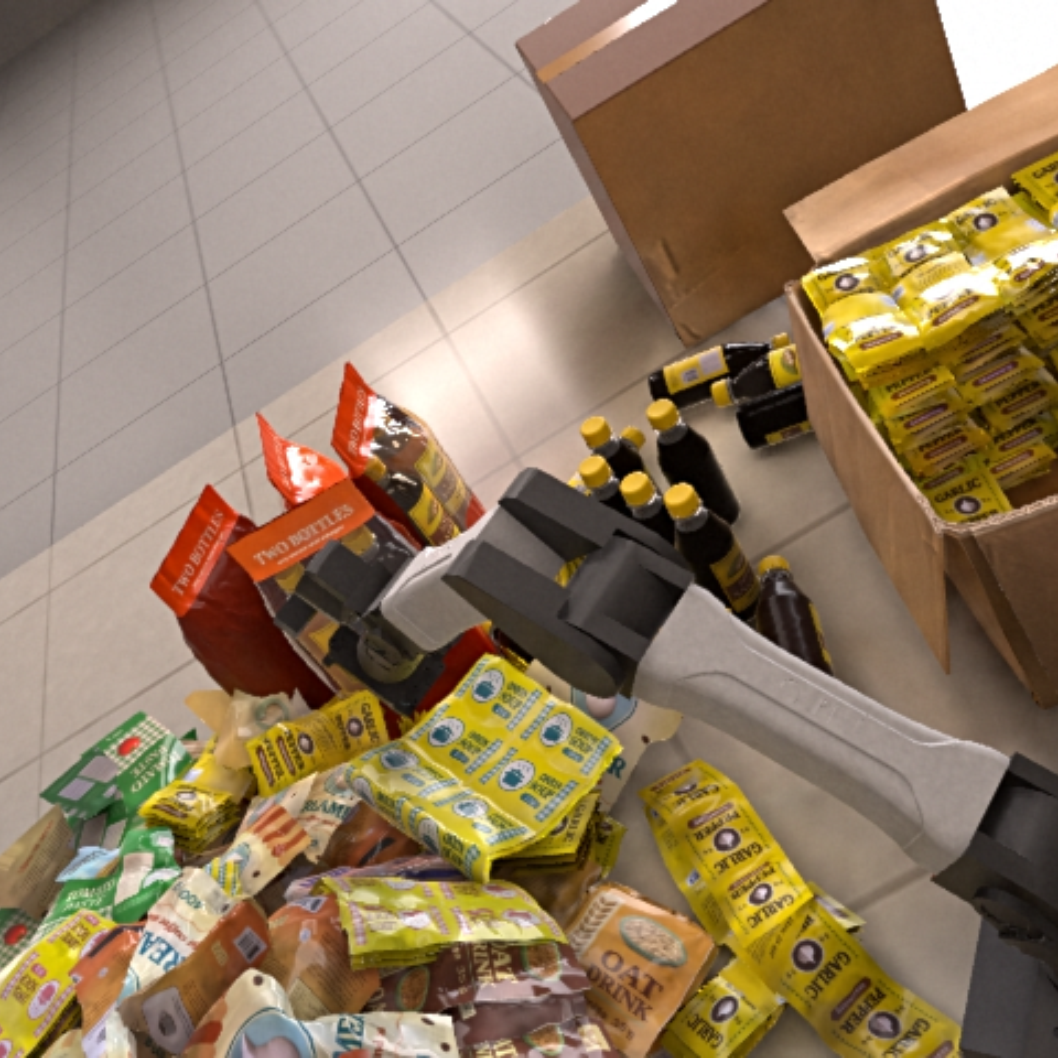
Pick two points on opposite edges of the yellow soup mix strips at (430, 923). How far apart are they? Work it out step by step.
Actual size ≈ 17.6 cm
Endpoints: (342, 923), (554, 923)
Apparent size = 554 − 342 = 212 px
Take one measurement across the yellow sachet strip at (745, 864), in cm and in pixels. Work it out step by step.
Actual size ≈ 9.2 cm
Endpoints: (690, 903), (777, 843)
Apparent size = √((777 − 690)² + (903 − 843)²) = 106 px
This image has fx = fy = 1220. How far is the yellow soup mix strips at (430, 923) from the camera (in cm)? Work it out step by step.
Distance from the camera = focal length × actual size / apparent size = 1220 × 17.6 / 212 = 101.3 cm
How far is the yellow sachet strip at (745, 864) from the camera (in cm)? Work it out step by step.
Distance from the camera = focal length × actual size / apparent size = 1220 × 9.2 / 106 = 105.9 cm
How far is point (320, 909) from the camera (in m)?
1.00
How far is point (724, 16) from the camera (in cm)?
140.5
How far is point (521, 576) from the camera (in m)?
0.73
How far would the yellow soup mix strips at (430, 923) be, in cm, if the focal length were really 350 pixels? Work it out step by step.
Distance from the camera = focal length × actual size / apparent size = 350 × 17.6 / 212 = 29.1 cm
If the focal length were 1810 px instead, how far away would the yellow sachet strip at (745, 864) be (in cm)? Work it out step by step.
Distance from the camera = focal length × actual size / apparent size = 1810 × 9.2 / 106 = 157.1 cm
